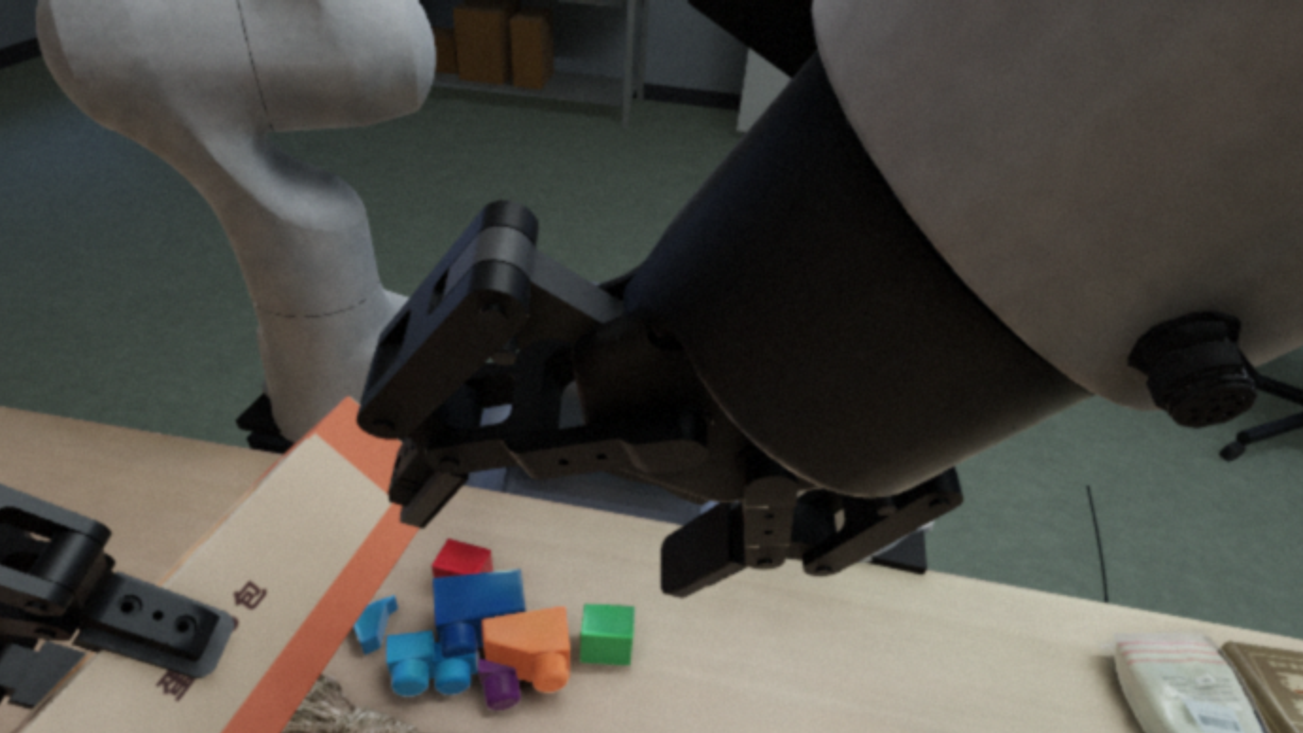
The camera is separated from the plastic packet at pixel (1213, 732) by 50.1 centimetres.
A grasp on the green block at pixel (601, 631) requires a jaw opening of about 4.0 centimetres.
In this image, the depth of the blue building block at pixel (456, 597) is roughly 54.2 centimetres.
